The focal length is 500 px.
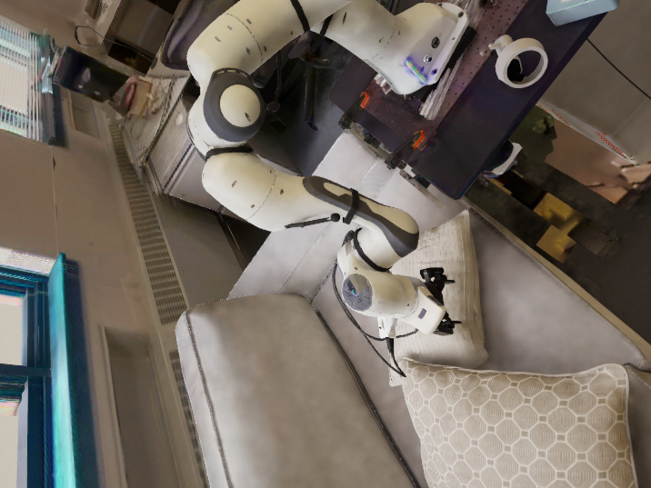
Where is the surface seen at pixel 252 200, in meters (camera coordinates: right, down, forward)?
(-0.130, -0.077, 0.868)

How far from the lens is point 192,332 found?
1592 millimetres

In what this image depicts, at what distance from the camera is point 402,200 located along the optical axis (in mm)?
1584

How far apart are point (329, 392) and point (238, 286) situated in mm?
687

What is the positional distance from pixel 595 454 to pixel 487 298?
1.466 feet

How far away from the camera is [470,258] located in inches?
50.20

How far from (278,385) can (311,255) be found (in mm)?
500

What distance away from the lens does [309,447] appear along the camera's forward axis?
4.269 feet

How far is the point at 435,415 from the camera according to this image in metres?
1.14

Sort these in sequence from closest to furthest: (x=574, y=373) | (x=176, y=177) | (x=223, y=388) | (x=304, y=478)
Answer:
(x=574, y=373) < (x=304, y=478) < (x=223, y=388) < (x=176, y=177)

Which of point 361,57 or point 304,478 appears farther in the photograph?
point 304,478

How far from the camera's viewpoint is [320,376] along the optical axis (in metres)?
1.51

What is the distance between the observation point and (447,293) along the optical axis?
124.5 cm

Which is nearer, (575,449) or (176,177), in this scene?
(575,449)

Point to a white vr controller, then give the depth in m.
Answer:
(503, 46), 1.017 m

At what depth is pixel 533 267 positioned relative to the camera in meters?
1.28

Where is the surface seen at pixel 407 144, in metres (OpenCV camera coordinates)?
(0.186, -0.230, 1.156)

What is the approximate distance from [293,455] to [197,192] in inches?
61.14
